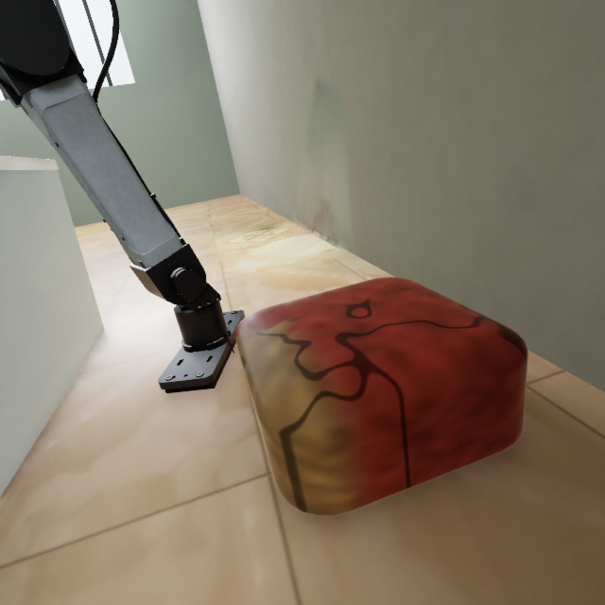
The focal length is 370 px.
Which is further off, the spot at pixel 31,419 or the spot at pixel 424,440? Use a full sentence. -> Between the spot at pixel 424,440 and the spot at pixel 31,419, the one that lies farther from the camera is the spot at pixel 31,419.
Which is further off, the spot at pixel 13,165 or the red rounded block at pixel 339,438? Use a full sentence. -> Between the red rounded block at pixel 339,438 and the spot at pixel 13,165, the one that lies farther from the camera is the spot at pixel 13,165.
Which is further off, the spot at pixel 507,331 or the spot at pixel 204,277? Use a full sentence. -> Between the spot at pixel 204,277 and the spot at pixel 507,331, the one that lies farther from the camera is the spot at pixel 204,277.
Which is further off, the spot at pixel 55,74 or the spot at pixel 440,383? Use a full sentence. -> Between the spot at pixel 440,383 and the spot at pixel 55,74, the one that lies farther from the camera is the spot at pixel 55,74.
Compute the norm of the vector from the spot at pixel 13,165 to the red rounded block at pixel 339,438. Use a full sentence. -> Measured point to point, the spot at pixel 13,165 and the red rounded block at pixel 339,438 are 50.5 cm apart.
